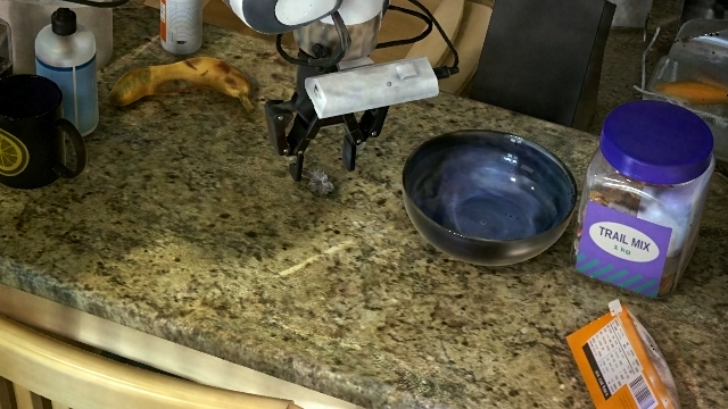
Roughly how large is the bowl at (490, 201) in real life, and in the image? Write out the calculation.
Real size ≈ 18.7 cm
Edge pixels: (404, 197), (577, 197)
Size in the image = 577 − 404 = 173 px
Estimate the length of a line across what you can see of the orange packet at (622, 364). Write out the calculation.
Real size ≈ 8.1 cm
Edge pixels: (584, 381), (659, 349)
Size in the image = √((659 − 584)² + (381 − 349)²) = 82 px
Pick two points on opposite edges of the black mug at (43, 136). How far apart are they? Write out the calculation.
Real size ≈ 11.9 cm
Edge pixels: (43, 77), (43, 186)
Size in the image = 186 − 77 = 109 px
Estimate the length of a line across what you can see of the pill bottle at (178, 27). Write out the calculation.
Real size ≈ 5.0 cm
Edge pixels: (160, 27), (202, 27)
Size in the image = 202 − 160 = 42 px
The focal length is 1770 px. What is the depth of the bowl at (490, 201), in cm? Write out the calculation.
Depth = focal length × real size / size in the image = 1770 × 18.7 / 173 = 191.3 cm
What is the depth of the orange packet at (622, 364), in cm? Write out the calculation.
Depth = focal length × real size / size in the image = 1770 × 8.1 / 82 = 174.8 cm
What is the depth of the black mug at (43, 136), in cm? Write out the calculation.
Depth = focal length × real size / size in the image = 1770 × 11.9 / 109 = 193.2 cm
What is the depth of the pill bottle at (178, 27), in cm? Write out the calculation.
Depth = focal length × real size / size in the image = 1770 × 5.0 / 42 = 210.7 cm
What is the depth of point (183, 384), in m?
1.635
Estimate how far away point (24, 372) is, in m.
1.684
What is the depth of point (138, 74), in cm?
206.7
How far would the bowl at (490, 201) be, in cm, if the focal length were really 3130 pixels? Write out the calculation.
Depth = focal length × real size / size in the image = 3130 × 18.7 / 173 = 338.3 cm
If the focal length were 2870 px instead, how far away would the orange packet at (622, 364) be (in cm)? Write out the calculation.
Depth = focal length × real size / size in the image = 2870 × 8.1 / 82 = 283.5 cm
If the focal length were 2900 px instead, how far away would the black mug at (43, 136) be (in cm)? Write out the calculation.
Depth = focal length × real size / size in the image = 2900 × 11.9 / 109 = 316.6 cm
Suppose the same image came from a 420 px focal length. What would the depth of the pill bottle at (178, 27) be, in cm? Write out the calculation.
Depth = focal length × real size / size in the image = 420 × 5.0 / 42 = 50.0 cm
